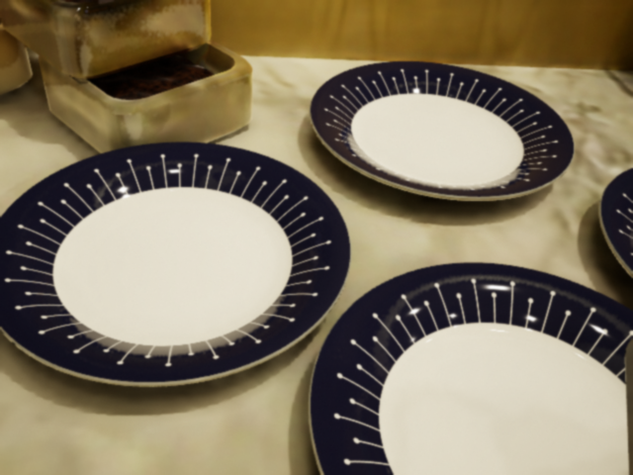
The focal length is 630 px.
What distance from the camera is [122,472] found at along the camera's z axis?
206mm

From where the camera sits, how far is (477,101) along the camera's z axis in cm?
40.4

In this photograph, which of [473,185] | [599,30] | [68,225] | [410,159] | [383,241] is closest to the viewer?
[68,225]

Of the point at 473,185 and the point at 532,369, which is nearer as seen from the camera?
the point at 532,369

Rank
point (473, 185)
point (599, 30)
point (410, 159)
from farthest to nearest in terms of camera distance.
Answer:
1. point (599, 30)
2. point (410, 159)
3. point (473, 185)

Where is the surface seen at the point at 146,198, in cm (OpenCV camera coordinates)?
(-8.3, -1.9, 30.8)

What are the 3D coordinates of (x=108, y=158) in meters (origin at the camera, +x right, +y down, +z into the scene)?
(-0.103, -0.039, 0.311)

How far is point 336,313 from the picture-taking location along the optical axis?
0.267 m

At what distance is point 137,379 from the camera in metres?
0.212

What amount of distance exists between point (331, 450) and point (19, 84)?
12.19 inches

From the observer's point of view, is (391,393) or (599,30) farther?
(599,30)

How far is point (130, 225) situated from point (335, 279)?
4.11 inches

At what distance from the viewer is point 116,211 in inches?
11.77

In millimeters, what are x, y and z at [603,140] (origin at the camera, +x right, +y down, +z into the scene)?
(181, -61, 397)

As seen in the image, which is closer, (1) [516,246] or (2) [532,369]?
(2) [532,369]

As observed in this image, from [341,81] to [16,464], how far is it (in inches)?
10.98

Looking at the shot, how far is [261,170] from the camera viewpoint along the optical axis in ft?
1.034

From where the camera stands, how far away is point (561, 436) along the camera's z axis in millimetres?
224

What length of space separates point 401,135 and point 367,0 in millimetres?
118

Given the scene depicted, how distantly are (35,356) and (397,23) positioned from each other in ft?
1.100

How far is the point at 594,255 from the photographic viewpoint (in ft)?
1.015

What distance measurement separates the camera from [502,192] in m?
0.313

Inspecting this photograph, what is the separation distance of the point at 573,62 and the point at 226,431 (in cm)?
39.3
